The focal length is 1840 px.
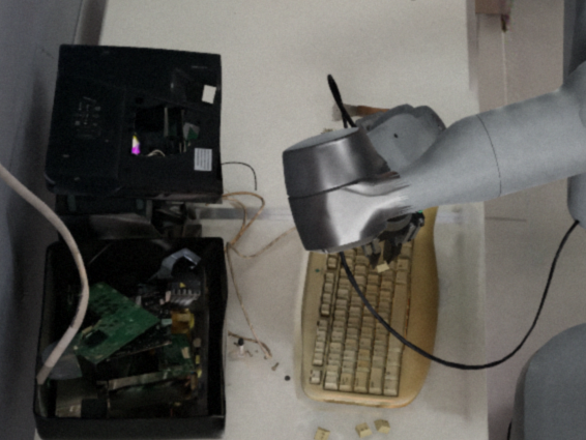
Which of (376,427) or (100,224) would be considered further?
(100,224)

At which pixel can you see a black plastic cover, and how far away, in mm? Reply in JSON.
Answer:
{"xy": [97, 142], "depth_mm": 2468}

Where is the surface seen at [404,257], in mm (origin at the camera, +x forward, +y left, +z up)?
(2528, -153, -51)

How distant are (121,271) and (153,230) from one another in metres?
0.073

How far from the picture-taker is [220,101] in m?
2.556

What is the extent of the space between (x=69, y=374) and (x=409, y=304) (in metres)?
0.474

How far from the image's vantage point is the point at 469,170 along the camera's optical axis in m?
1.827

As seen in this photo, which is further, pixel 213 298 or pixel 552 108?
pixel 213 298

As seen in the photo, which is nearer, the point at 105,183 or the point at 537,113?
the point at 537,113

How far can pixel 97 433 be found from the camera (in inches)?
89.75

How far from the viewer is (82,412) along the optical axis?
7.500ft

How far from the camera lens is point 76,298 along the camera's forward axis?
245.4 centimetres

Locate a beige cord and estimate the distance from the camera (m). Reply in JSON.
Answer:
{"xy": [258, 342], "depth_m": 2.416}

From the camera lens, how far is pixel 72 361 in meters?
2.320

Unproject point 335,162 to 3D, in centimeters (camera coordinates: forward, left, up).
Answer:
(181.1, -4.2, 5.7)

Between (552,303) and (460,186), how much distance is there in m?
1.409

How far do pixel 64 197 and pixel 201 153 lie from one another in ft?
0.752

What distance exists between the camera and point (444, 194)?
183.1 cm

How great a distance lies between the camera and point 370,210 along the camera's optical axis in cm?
181.7
